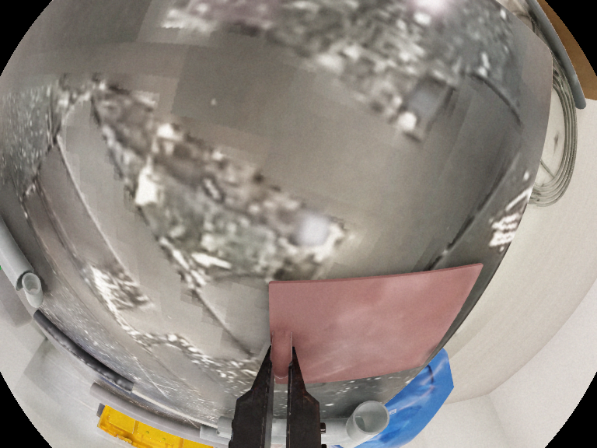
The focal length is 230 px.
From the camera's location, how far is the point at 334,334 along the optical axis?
98 mm

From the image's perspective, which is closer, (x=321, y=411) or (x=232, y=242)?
(x=232, y=242)

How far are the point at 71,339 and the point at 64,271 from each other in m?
0.140

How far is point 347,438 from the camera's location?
0.148 metres

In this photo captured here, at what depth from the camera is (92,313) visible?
0.106m

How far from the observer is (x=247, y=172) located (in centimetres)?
6.7

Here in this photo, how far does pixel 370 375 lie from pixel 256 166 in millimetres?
143

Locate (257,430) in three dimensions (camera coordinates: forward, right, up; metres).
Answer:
(0.058, -0.015, -0.074)

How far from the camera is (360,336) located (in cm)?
10.0

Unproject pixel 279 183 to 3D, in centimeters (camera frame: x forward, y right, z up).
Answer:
(6.9, -0.6, 1.2)

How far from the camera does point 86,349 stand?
0.460 ft

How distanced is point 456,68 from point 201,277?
121 mm

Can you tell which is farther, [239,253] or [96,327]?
[96,327]

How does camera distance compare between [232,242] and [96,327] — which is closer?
[232,242]

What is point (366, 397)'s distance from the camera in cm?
15.2

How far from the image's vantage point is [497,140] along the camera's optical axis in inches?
2.34
